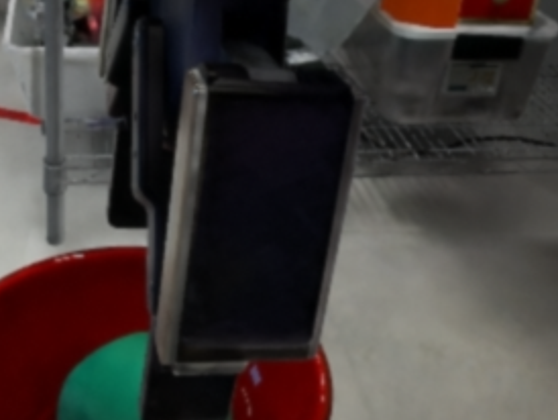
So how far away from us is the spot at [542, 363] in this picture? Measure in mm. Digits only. 1181
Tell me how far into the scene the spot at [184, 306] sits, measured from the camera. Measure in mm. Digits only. 166
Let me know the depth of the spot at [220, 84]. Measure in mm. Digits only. 149
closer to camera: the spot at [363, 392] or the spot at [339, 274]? spot at [363, 392]
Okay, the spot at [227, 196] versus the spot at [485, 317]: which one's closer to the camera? spot at [227, 196]
